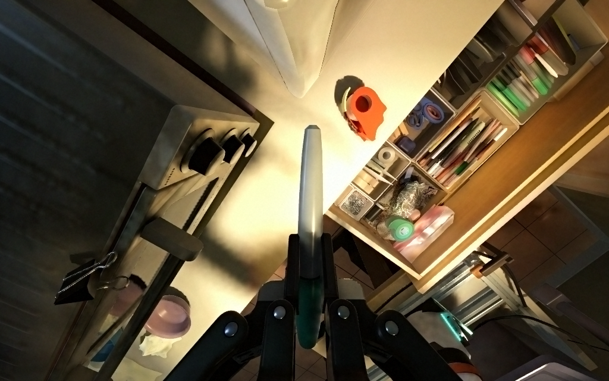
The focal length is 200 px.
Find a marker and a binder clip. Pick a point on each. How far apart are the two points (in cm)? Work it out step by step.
Marker: pixel (312, 165), depth ≈ 10.7 cm
Binder clip: pixel (75, 289), depth ≈ 15.4 cm
Difference across the image ≈ 19.6 cm
Depth difference = 15.4 - 10.7 = 4.7 cm
Distance = √(difference across the image² + depth difference²) = √(19.6² + 4.7²) = 20.2 cm
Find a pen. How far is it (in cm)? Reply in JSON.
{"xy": [498, 128], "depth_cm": 53.4}
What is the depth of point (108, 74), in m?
0.14
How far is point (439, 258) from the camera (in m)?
0.55
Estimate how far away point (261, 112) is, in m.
0.38
